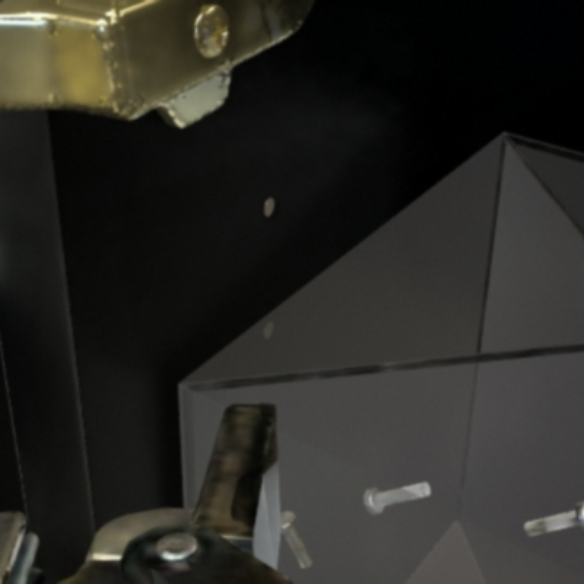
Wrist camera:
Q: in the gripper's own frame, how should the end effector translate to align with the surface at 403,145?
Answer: Left by 2.0 cm, up by 1.7 cm.
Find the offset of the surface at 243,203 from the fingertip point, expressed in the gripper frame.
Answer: Left by 5.6 cm, up by 2.0 cm, forward by 6.4 cm.
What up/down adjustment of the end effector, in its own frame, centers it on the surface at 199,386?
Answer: Down by 1.2 cm.
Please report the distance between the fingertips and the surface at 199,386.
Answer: 7.6 cm.
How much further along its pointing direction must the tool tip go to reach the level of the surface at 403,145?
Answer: 14.8 cm.
